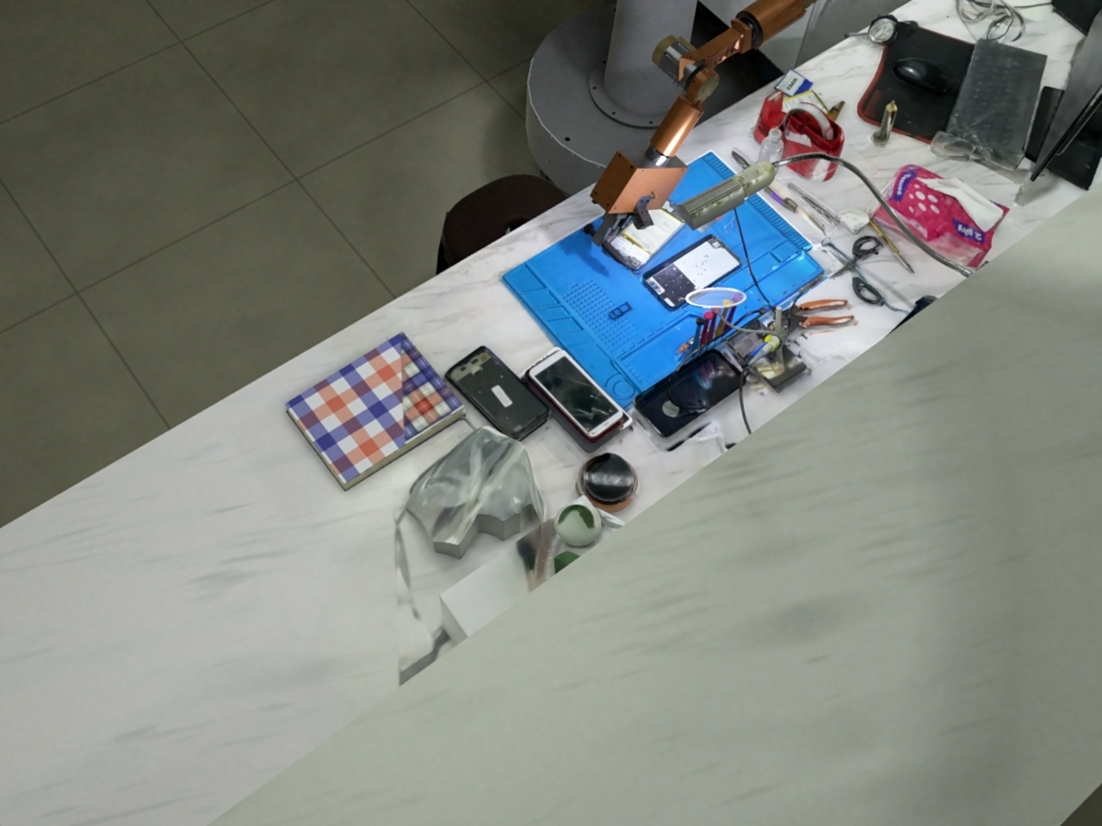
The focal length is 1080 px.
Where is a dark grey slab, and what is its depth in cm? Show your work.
Position in the image: (993, 106)
Edge pixels: (959, 95), (1033, 114)
Size in pixels = √((1033 − 959)² + (114 − 95)²) = 76 px
Real size ≈ 13.0 cm
Distance from the camera = focal length × real size ÷ size in pixels = 1080 × 13.0 ÷ 76 = 184.7 cm
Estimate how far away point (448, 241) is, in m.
2.147
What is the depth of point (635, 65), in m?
2.322
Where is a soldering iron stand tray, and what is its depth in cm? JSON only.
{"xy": [781, 369], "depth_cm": 164.3}
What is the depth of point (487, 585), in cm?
133.4
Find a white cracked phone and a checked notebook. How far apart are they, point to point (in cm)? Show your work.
White cracked phone: pixel (592, 400), depth ≈ 158.7 cm
Checked notebook: pixel (343, 406), depth ≈ 156.9 cm
Gap in the image plane ≈ 36.3 cm
Depth gap = 158.7 − 156.9 = 1.8 cm
Straight-line distance = √(gap in the image plane² + depth gap²) = √(36.3² + 1.8²) = 36.3 cm
